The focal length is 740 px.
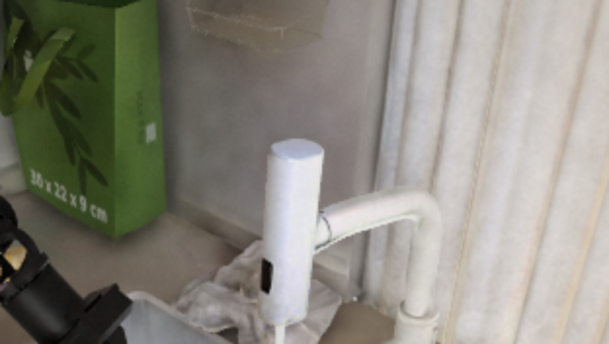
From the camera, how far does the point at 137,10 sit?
34.55 inches

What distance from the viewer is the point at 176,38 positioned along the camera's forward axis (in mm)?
929

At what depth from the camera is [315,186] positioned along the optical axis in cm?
53.4

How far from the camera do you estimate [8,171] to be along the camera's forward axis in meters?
1.065

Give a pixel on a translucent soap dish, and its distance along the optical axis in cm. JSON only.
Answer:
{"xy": [268, 22], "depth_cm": 75.4}

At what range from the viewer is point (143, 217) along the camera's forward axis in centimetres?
98.9

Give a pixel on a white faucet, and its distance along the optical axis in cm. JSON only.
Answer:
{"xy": [293, 217], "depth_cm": 53.3}

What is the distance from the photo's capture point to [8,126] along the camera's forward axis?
1.043 m

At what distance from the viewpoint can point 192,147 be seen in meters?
0.979

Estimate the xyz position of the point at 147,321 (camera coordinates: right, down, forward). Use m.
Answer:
(-0.198, 0.187, 0.905)

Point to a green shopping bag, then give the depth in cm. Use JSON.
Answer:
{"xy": [94, 108], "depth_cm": 91.1}

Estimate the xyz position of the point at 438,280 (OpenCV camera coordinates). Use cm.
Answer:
(14.7, 12.2, 83.0)

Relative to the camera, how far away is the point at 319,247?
56.8cm
